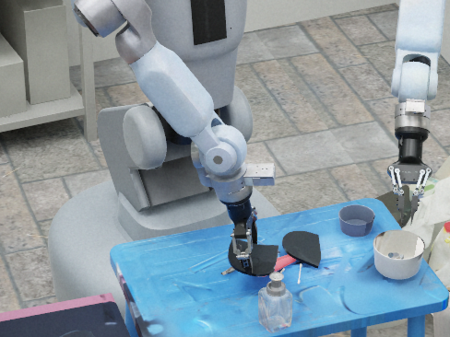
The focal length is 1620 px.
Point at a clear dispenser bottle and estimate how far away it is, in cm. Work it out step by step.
Position in the image: (281, 307)
Edge pixels: (258, 310), (292, 310)
Apparent span = 292 − 258 = 34 px
Actual span ≈ 6.9 cm
Distance from the camera = focal length × actual span / apparent span = 1620 × 6.9 / 34 = 328.8 cm
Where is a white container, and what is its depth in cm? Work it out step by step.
Position in the image: (387, 267)
Edge pixels: (374, 254), (423, 254)
Apparent span = 423 − 374 = 49 px
Actual span ≈ 10.1 cm
Distance from the camera = focal length × actual span / apparent span = 1620 × 10.1 / 49 = 333.9 cm
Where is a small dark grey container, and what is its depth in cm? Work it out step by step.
Position in the image: (353, 218)
Edge pixels: (339, 220), (373, 220)
Apparent span = 373 − 339 = 34 px
Actual span ≈ 7.4 cm
Distance from the camera = focal length × actual span / apparent span = 1620 × 7.4 / 34 = 352.6 cm
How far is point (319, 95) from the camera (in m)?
4.986
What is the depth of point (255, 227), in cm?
333.7
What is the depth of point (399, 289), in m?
3.365
